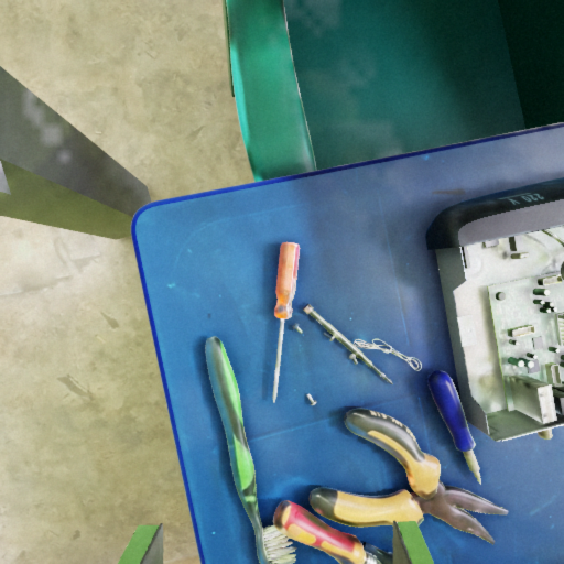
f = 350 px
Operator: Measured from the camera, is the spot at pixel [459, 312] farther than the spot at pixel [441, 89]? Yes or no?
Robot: No.
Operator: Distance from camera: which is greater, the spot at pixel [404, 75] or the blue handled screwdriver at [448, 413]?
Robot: The spot at pixel [404, 75].
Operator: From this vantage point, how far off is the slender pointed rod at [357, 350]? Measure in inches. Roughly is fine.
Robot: 11 in.
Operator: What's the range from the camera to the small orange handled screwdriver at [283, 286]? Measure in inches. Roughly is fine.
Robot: 10 in.
